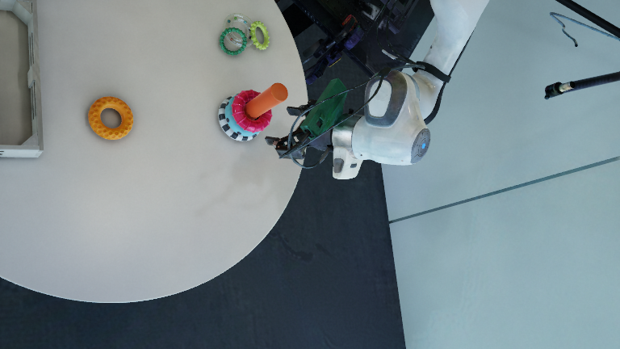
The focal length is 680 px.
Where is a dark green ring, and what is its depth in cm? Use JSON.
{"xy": [240, 31], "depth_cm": 155.5}
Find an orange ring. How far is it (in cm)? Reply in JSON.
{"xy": [94, 111], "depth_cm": 134.8}
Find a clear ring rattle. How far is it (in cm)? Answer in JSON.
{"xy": [245, 22], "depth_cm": 159.0}
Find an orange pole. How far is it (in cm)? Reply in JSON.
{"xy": [278, 89], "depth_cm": 138.2}
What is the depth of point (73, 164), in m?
1.327
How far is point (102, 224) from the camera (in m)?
1.330
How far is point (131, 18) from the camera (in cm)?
146.0
